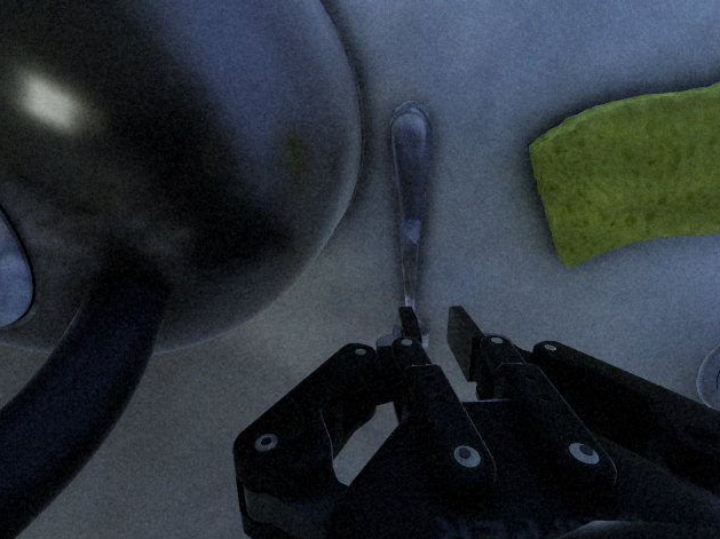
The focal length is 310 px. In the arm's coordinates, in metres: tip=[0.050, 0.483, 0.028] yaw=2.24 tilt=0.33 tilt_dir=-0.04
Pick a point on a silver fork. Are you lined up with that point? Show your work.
Silver fork: at (410, 176)
Spot straight below the gripper: (431, 275)
Error right in the image ~ -0.018 m
Error up in the image ~ 0.065 m
Image right, in the arm's axes = (cos(yaw), sin(yaw)) = (cos(2.24), sin(2.24)) = (-0.620, 0.784)
Image up, in the arm's axes = (-sin(yaw), cos(yaw)) = (-0.784, -0.620)
Move = error right * image right + error up * image up = -0.018 * (-0.620, 0.784) + 0.065 * (-0.784, -0.620) = (-0.040, -0.054) m
New position = tip + move = (0.050, 0.483) + (-0.040, -0.054) = (0.010, 0.429) m
Distance to move = sqrt((-0.040)**2 + (-0.054)**2) = 0.067 m
Lined up (within 0.02 m)? 0.067 >= 0.02, so no
